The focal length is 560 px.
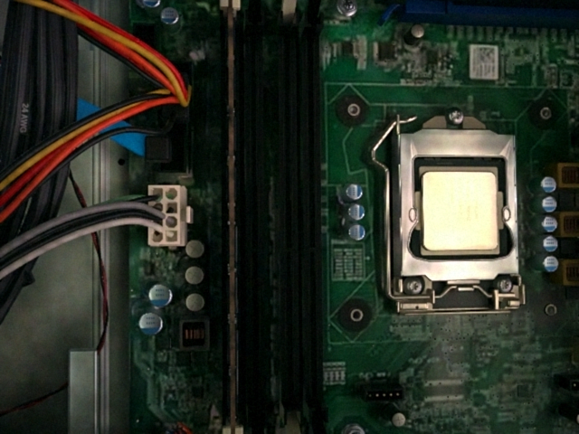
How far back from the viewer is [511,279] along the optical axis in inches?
8.23

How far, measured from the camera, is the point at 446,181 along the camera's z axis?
0.661ft

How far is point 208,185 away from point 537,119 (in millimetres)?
128

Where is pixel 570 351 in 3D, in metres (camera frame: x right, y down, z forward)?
(0.107, 0.051, 0.213)

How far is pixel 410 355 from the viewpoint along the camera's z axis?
20.5 cm

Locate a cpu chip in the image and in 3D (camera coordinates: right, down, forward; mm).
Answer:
[462, 199], at (63, -6, 202)

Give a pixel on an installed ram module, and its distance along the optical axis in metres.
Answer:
[228, 33], 0.169 metres

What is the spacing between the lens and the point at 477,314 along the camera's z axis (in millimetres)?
209

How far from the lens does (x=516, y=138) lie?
0.700 feet

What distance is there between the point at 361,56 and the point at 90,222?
11.5 centimetres

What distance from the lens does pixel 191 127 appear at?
0.199 metres

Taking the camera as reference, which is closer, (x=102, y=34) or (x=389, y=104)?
(x=102, y=34)

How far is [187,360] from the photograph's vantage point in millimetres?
195

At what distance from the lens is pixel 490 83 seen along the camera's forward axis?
0.213 m

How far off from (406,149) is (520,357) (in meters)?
0.090

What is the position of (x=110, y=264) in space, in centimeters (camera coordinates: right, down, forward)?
(-6.5, 1.7, 20.3)

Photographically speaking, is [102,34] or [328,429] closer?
[102,34]

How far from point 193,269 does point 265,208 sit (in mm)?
34

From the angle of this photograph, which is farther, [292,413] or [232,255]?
[292,413]
